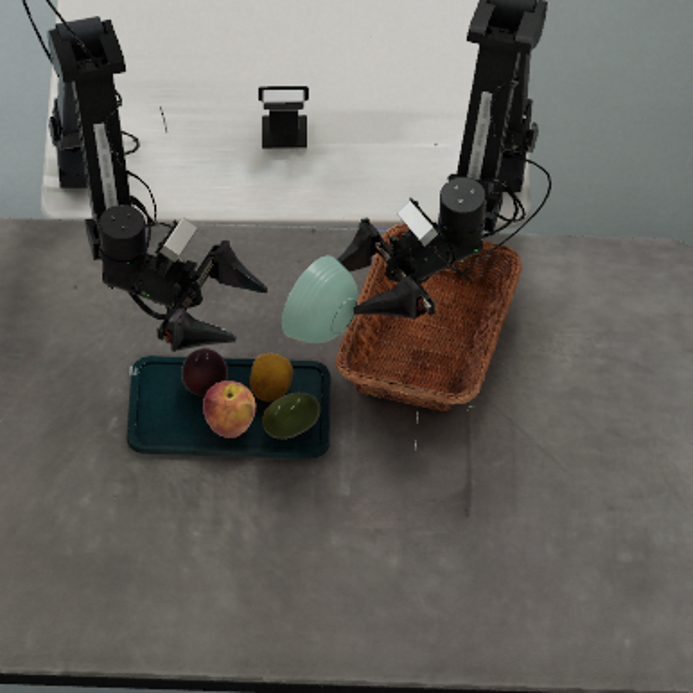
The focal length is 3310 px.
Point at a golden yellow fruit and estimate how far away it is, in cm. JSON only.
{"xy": [270, 381], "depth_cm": 443.7}
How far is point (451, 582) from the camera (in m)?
4.281
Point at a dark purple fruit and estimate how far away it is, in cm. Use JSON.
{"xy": [200, 370], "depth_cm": 443.4}
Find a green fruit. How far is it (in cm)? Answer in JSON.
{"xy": [279, 415], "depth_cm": 439.2}
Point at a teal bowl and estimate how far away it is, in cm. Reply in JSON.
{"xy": [306, 306], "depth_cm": 429.0}
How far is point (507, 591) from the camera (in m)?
4.271
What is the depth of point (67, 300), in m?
4.599
